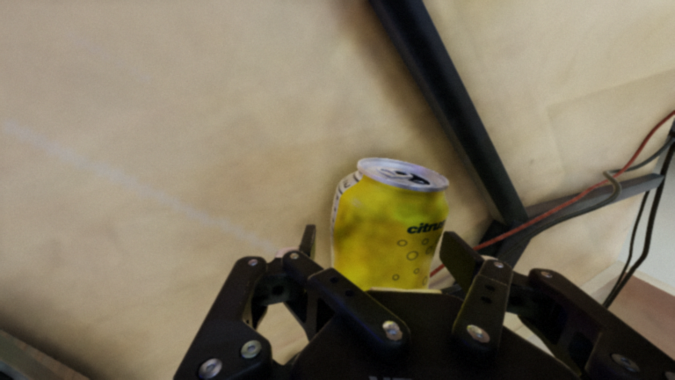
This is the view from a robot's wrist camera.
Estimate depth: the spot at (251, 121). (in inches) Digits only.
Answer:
5.2
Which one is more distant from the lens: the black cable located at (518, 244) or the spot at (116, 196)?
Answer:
black cable located at (518, 244)
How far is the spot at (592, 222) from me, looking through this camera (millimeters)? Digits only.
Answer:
332
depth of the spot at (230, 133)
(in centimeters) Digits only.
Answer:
13.0
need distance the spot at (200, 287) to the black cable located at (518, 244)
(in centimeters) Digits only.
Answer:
27.4
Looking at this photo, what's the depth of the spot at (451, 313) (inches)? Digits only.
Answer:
3.3
